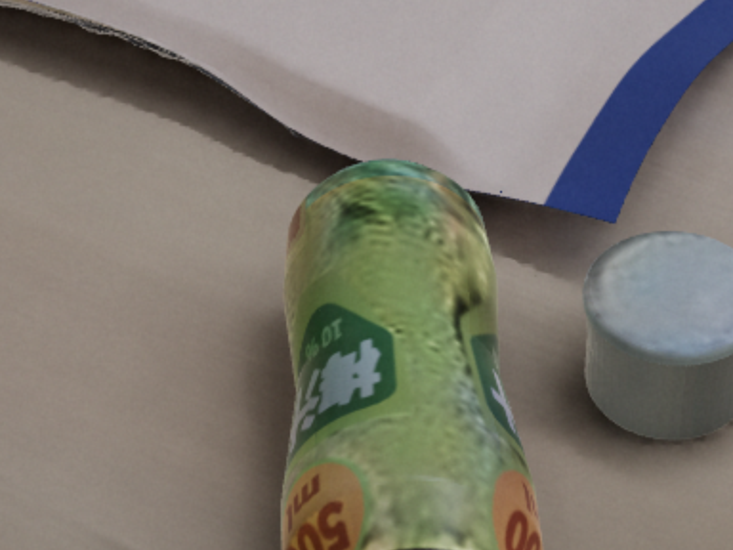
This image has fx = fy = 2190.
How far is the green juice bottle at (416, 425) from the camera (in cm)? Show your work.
Actual span ≈ 6.1 cm
Opposite edges: (290, 437), (513, 416)
Span in the image = √((513 − 290)² + (437 − 416)²) = 224 px
Distance = focal length × actual span ÷ span in the image = 2190 × 6.1 ÷ 224 = 59.6 cm
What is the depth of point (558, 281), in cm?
71.6
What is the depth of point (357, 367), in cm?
59.8
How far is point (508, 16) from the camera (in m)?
0.784
